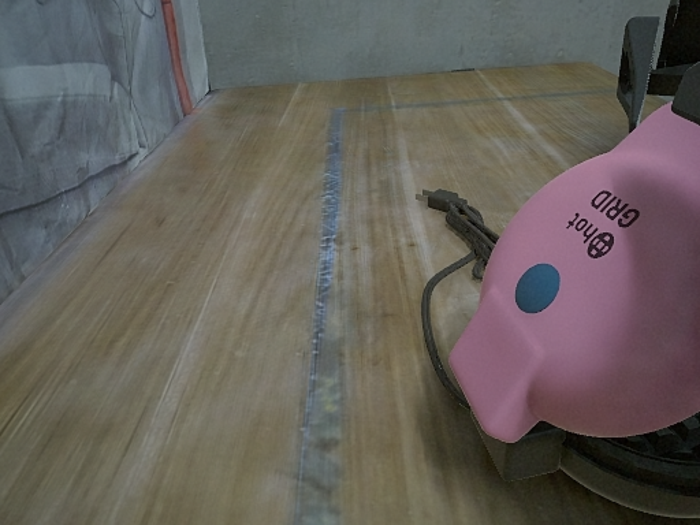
Q: What's the depth of point (164,186) in this frame?
A: 61 cm
B: 42 cm
C: 29 cm
A: A: 61 cm
Q: What's the depth of point (12,203) in this frame?
A: 30 cm
B: 20 cm
C: 67 cm
D: 45 cm
A: D: 45 cm
Q: What's the depth of point (245,492) in this frame?
A: 50 cm
B: 26 cm
A: B: 26 cm
Q: What's the depth of point (391,168) in this frame?
A: 36 cm
B: 60 cm
C: 102 cm
D: 21 cm
A: B: 60 cm
Q: What's the depth of point (112,342) in this frame?
A: 56 cm
B: 37 cm
C: 24 cm
D: 16 cm
A: B: 37 cm
